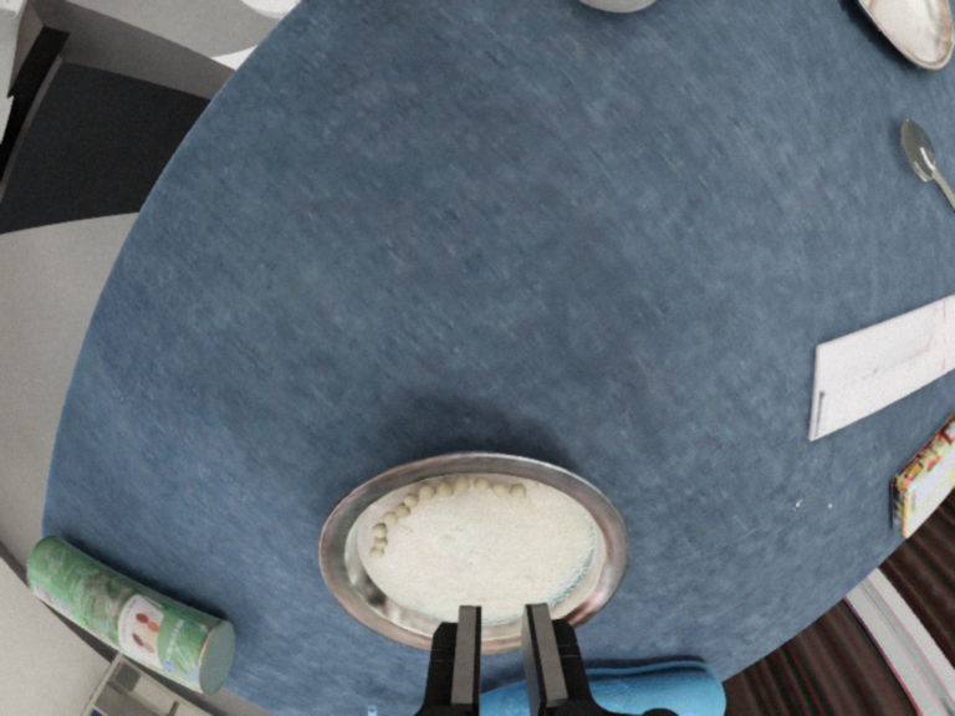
Prompt: The gripper tips — how far from the yellow pack? Reply in plain English.
Response: The yellow pack lies roughly 333 mm from the fingertips.

Prompt: The gripper tips — how far from the bowl @ x=355, y=512? Reply in plain English.
Response: The bowl @ x=355, y=512 lies roughly 77 mm from the fingertips.

Prompt: The gripper tips — how far from the white folding stand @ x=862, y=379? Reply in plain English.
Response: The white folding stand lies roughly 234 mm from the fingertips.

Prompt: The gripper tips — how far from the green chips can @ x=111, y=610? Reply in plain English.
Response: The green chips can @ x=111, y=610 lies roughly 316 mm from the fingertips.

Prompt: The gripper tips — how far from point x=168, y=419? Reply in plain English.
Response: Point x=168, y=419 lies roughly 202 mm from the fingertips.

